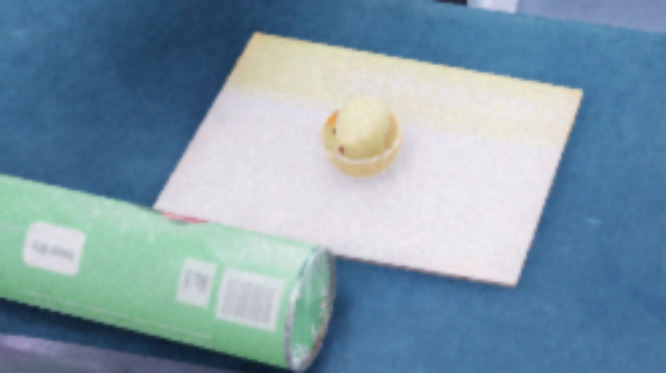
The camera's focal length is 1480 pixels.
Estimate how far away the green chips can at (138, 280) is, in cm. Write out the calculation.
True span ≈ 6.3 cm
Endpoints: (127, 327), (156, 209)
Span in the image = √((156 − 127)² + (327 − 209)²) = 122 px
Depth = focal length × true span ÷ span in the image = 1480 × 6.3 ÷ 122 = 76.4 cm
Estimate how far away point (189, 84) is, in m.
0.909
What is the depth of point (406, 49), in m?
0.912
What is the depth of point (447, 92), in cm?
88.1
